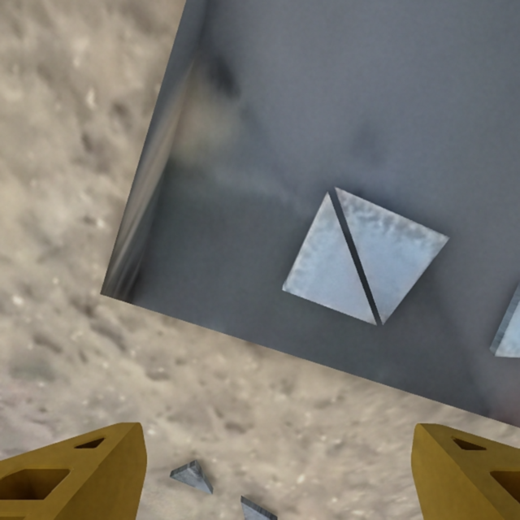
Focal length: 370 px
Operator: Is the steel triangle offcut near (191, 472) left or right of the robot hand? Tell me briefly.
Robot: Going by the photo, left.
Operator: How far should I advance the hand so its fingertips are level with the steel triangle offcut near (191, 472)? Tell me briefly.
Robot: Approximately 5.5 centimeters.
Operator: I'd like to know the vertical offset, gripper frame, from my fingers' line to the steel triangle offcut near (191, 472). Tell me briefly.
Robot: Just 7.9 centimeters down.
Operator: How far away from the fingertips is the spot at pixel (509, 264)? Tell me briefly.
Robot: I estimate 8.1 centimeters.
Operator: How far is the spot at pixel (388, 99) displaced sideways from the gripper fingers? Tell me briefly.
Robot: Close to 2.6 centimeters to the right.
Operator: Along the approach vector, what's the offset from the TCP to the spot at pixel (127, 273)? Tell me briefly.
Robot: Looks like 2.7 centimeters.
